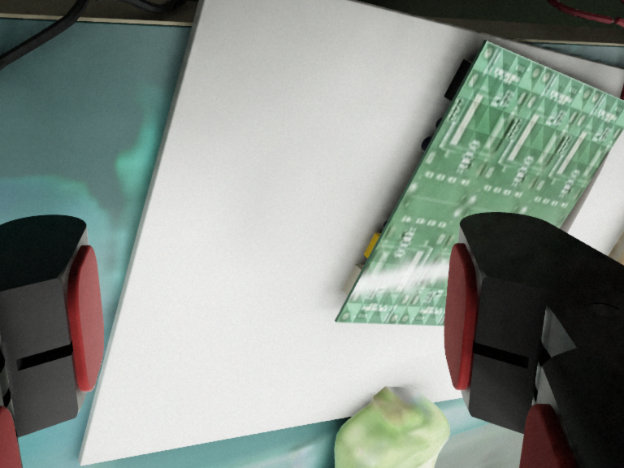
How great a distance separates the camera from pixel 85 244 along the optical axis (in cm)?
18.6

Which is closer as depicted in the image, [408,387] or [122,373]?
[122,373]

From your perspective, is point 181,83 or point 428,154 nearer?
point 181,83

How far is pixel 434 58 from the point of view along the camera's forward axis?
0.298 metres

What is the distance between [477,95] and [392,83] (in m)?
0.039

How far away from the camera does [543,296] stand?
0.154 meters

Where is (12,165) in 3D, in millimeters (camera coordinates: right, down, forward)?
(-102, -23, 233)

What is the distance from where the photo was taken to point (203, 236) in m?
0.286

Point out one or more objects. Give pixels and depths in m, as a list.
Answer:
- green circuit board (519, 141): 0.337 m
- light green cylinder (403, 447): 0.400 m

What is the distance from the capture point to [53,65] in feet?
0.729

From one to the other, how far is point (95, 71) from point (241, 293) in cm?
12.5

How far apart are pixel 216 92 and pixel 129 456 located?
0.625ft

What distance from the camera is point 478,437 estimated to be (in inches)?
21.50

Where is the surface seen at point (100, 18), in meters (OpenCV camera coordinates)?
(-0.068, -0.069, 0.222)

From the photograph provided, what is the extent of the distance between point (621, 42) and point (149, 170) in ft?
0.840

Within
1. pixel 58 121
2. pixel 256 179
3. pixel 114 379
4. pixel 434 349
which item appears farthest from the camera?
pixel 434 349

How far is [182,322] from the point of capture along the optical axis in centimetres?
30.7

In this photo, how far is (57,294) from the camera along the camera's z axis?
0.157 metres
